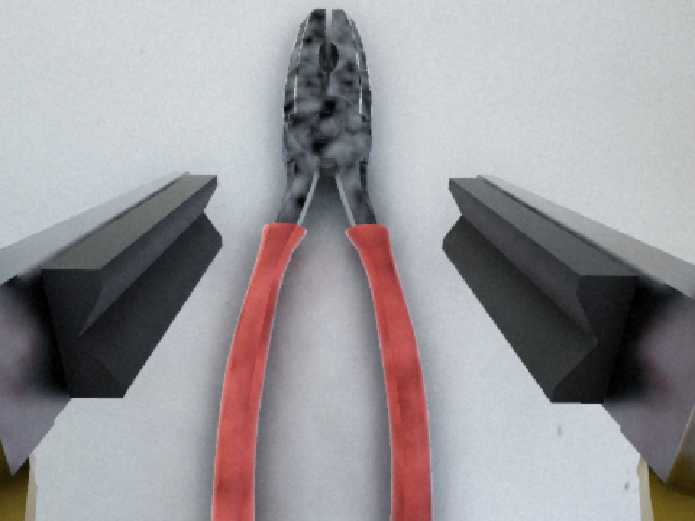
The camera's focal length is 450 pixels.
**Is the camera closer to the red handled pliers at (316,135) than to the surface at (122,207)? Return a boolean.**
false

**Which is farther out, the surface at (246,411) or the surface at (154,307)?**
the surface at (246,411)

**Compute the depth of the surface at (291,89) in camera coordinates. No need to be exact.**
15 centimetres

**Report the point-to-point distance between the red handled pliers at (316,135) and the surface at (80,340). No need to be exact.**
10 centimetres

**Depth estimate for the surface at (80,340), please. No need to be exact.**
6 centimetres

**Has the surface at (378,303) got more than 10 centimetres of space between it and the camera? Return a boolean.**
true

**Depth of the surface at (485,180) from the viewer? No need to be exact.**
12 centimetres

